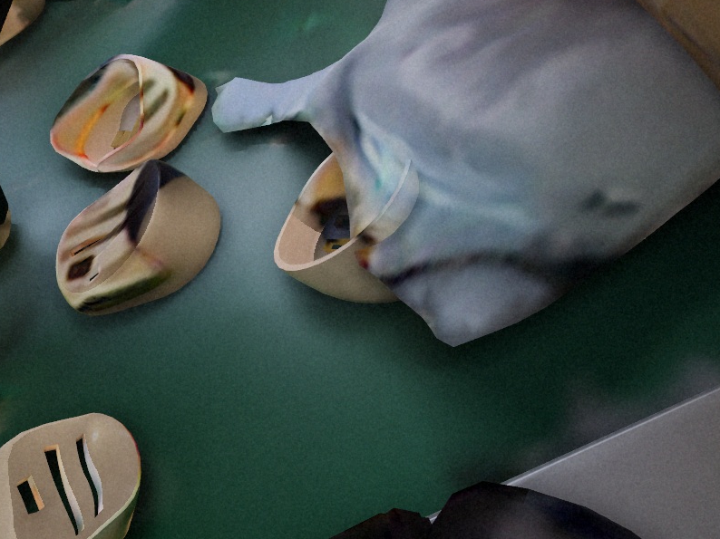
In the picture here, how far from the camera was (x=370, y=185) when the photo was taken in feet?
0.836

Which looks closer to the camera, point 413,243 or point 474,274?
point 474,274

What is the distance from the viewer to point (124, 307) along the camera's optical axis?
0.290 m

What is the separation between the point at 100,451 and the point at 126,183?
0.104m

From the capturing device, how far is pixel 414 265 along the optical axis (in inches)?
8.72

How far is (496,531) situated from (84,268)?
7.94 inches

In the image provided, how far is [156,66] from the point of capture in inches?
13.90

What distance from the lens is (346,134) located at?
271mm

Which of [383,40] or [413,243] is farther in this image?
[383,40]

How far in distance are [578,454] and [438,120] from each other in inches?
3.76

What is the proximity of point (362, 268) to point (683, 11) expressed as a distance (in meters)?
0.104

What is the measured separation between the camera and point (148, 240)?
279 mm

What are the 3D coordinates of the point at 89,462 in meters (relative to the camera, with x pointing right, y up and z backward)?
(-0.079, -0.056, -0.251)

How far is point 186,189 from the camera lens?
0.295 m

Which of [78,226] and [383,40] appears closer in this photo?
[383,40]

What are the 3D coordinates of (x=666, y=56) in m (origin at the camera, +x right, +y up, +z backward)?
(0.078, 0.055, -0.225)

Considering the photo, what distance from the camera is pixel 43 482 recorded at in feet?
0.829

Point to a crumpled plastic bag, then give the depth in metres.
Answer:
(502, 125), 0.218 metres
